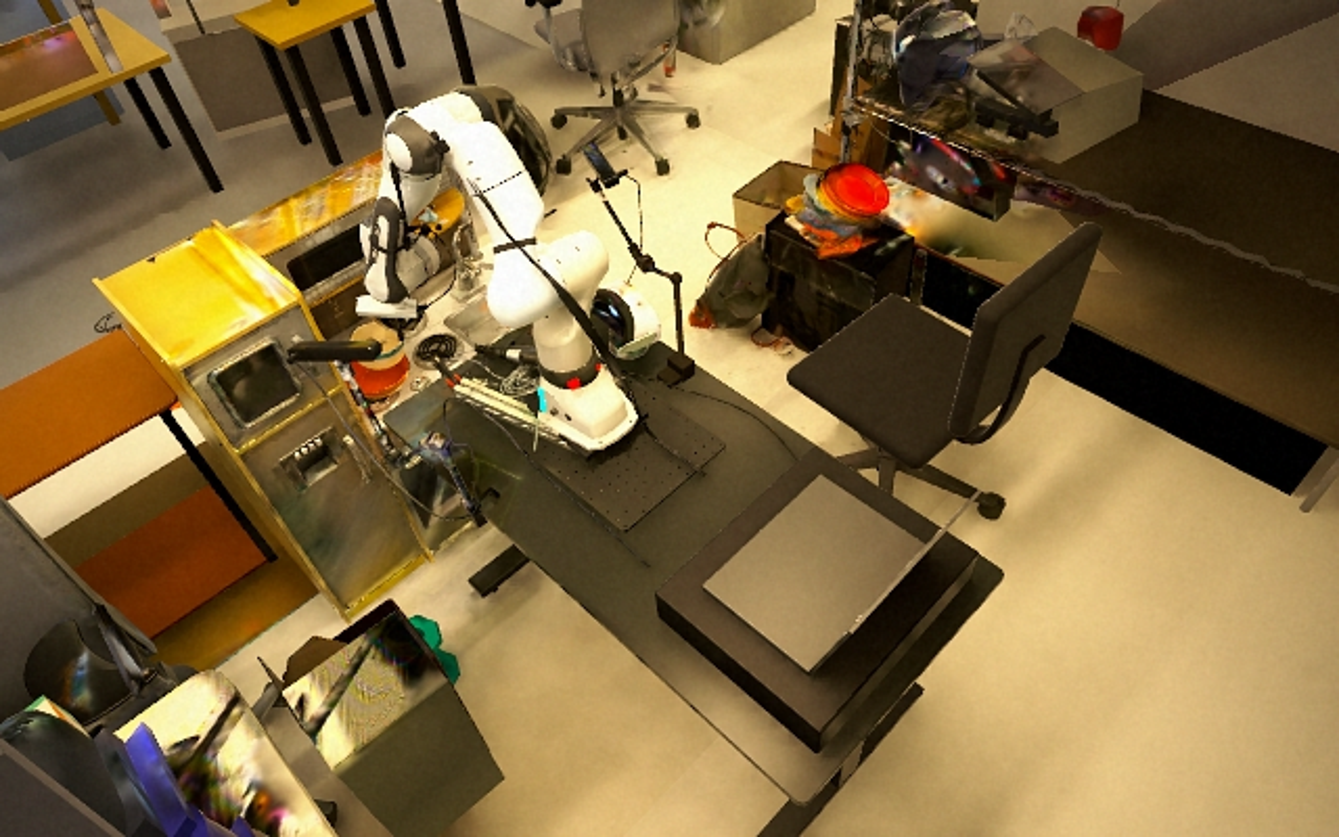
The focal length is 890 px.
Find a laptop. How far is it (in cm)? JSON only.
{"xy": [781, 595], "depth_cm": 152.0}
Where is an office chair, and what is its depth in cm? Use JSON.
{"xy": [911, 398], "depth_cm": 223.6}
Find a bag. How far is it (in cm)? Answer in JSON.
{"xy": [731, 306], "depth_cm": 291.1}
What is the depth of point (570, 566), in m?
1.708
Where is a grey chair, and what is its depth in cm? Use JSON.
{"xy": [641, 30], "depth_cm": 348.8}
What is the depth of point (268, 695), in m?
2.231
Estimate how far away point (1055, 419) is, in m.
2.774
